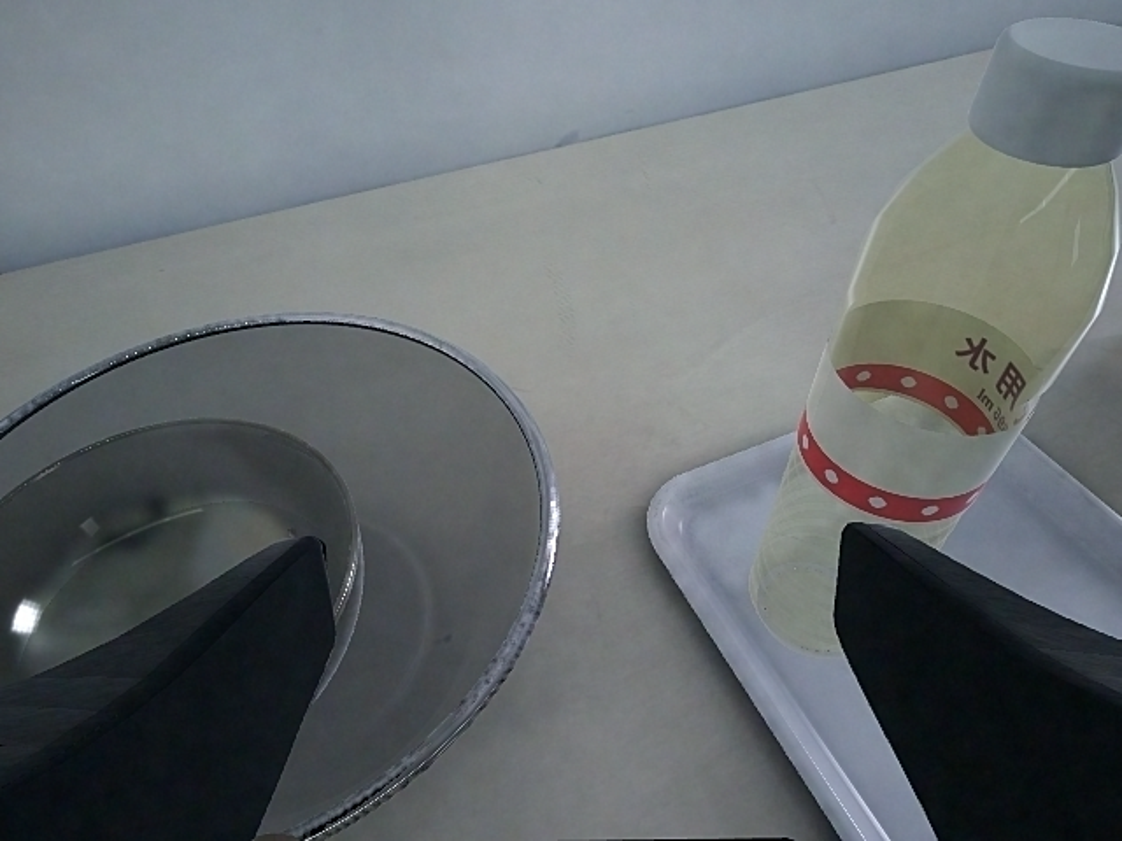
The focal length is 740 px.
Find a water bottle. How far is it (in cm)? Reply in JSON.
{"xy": [961, 381], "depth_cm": 17.5}
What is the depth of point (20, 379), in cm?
40.6
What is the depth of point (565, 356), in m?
0.42
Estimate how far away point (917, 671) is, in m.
0.10
